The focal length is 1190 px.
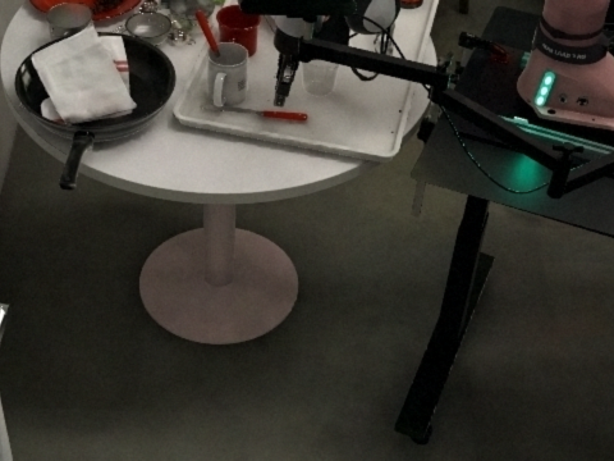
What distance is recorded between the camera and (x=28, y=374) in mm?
2759

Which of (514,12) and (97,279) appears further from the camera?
(97,279)

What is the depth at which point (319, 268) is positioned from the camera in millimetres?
3061

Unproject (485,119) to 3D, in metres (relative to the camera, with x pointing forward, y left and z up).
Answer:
(1.721, -0.258, 0.160)

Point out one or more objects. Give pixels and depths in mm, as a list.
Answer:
- red handled knife [265, 113]: 2323 mm
- white mug [234, 73]: 2294 mm
- red plate [133, 3]: 2560 mm
- white cloth [87, 71]: 2283 mm

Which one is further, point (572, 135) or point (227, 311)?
point (227, 311)

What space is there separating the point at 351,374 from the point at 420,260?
1.424 ft

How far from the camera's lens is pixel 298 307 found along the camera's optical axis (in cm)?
295.8

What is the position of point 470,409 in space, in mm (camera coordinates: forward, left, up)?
(2761, -379, -414)

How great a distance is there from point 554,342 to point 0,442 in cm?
152.0

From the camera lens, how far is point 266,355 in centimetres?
284.2

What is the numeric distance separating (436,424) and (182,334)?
0.642 metres

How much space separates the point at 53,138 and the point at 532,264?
1402 millimetres

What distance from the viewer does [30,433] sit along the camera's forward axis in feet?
8.661

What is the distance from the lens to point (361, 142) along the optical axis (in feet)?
7.510

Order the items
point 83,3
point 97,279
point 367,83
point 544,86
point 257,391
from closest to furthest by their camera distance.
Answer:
point 544,86
point 367,83
point 83,3
point 257,391
point 97,279

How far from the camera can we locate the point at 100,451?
2.617 meters

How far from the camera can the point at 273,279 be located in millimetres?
2993
